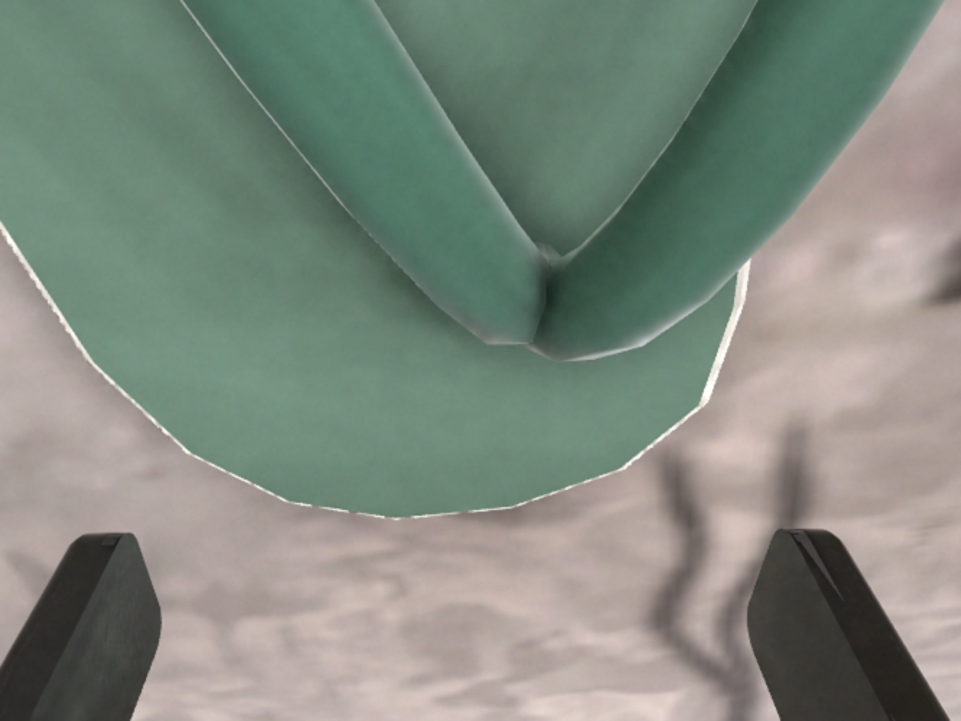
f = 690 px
required vertical gripper shift to the spot at [957, 626], wrist frame: 2.4 in down
the spot at [54, 503] lateral offset from the gripper axis: 3.0 in to the left
jaw tip to the spot at [347, 639] distance: 2.8 in
jaw tips to the spot at [54, 503] forward along the tool axis: 0.8 in
